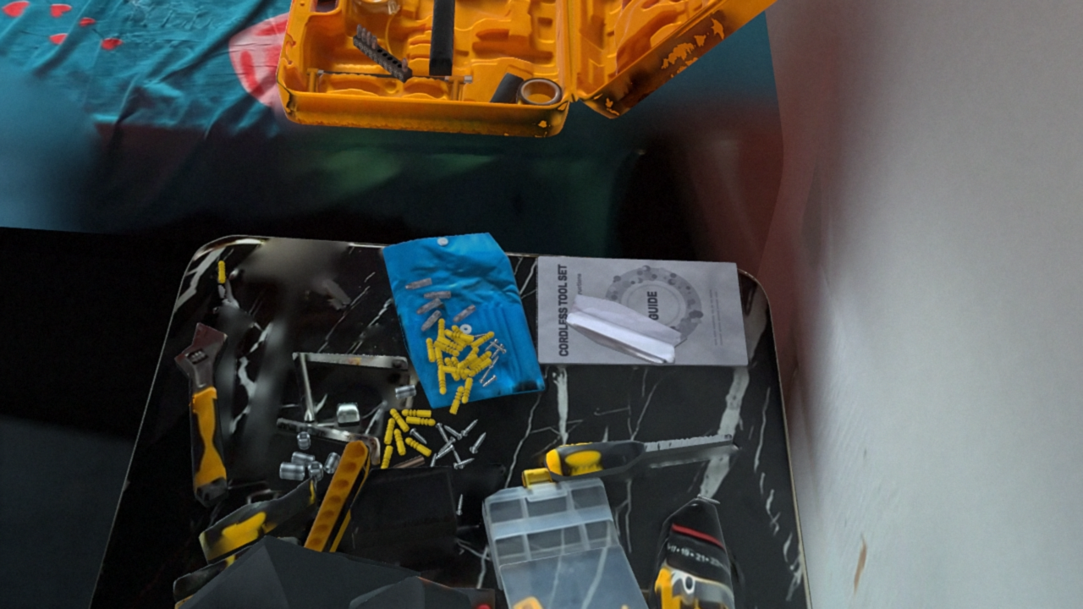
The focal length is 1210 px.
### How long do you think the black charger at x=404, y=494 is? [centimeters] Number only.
8

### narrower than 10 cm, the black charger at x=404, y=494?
Yes

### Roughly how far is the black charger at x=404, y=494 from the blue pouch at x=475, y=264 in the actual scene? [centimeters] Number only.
25

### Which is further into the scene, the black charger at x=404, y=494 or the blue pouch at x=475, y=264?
blue pouch

